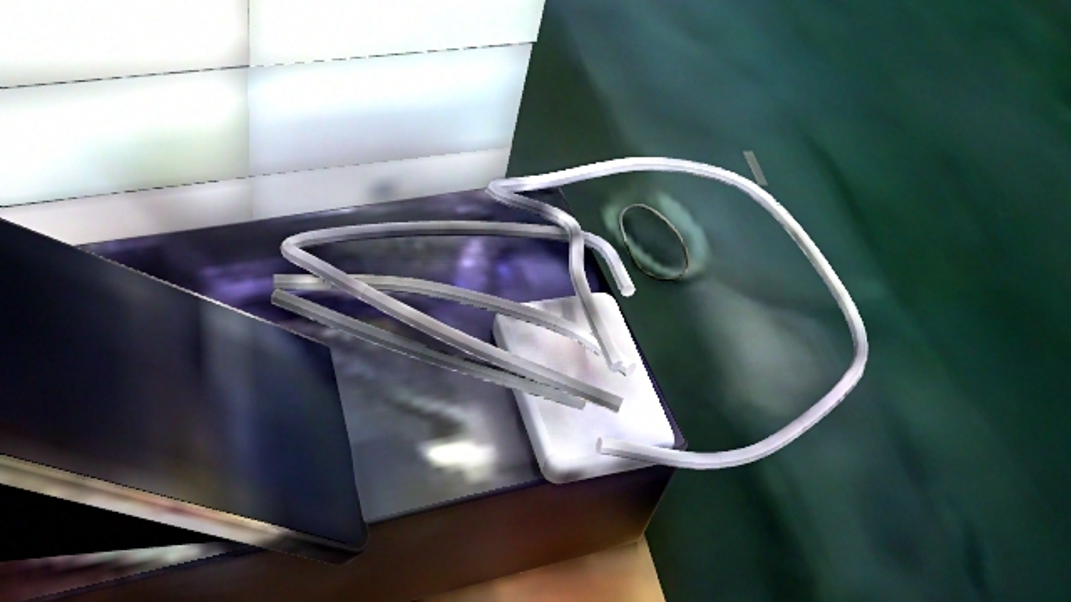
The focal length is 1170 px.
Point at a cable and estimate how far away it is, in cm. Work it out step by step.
Pixel: (491, 370)
Opposite edges: (271, 297), (583, 407)
Span in the image = sqrt((583 - 271)^2 + (407 - 297)^2) = 331 px
Physical span: about 9.6 cm
Depth = focal length * physical span / span in the image = 1170 * 9.6 / 331 = 33.9 cm
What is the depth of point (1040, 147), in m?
0.591
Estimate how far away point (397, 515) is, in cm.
31.7
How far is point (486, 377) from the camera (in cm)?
32.4
